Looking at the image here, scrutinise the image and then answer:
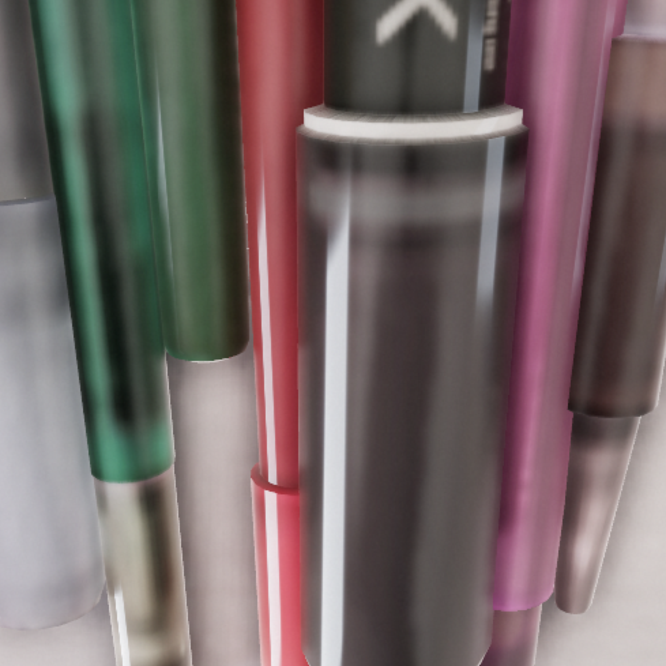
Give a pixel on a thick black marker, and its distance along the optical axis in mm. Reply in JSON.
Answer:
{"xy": [391, 418], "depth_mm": 84}

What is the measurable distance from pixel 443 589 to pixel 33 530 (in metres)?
0.037

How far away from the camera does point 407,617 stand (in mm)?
90

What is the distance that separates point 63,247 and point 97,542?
2.9 cm

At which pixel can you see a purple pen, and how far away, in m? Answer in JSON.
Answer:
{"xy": [555, 48], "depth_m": 0.080}

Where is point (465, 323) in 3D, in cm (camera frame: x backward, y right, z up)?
(-8.2, 1.1, 0.1)

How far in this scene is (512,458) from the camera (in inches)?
3.63

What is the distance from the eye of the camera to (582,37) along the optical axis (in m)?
0.080

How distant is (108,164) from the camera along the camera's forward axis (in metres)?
0.087

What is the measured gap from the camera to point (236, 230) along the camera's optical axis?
0.303 feet

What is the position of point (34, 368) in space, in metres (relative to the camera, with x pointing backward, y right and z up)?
(-0.091, -0.026, -0.003)

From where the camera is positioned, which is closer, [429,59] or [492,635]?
[429,59]

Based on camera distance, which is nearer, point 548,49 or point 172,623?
point 548,49

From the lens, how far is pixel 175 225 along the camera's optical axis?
9.0 cm

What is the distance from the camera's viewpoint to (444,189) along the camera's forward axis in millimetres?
78

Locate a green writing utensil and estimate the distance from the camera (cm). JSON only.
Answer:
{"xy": [142, 602], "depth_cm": 10.2}

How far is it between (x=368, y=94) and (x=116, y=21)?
2.2 centimetres

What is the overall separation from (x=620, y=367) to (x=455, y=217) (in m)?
0.022

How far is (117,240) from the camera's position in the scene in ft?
0.294
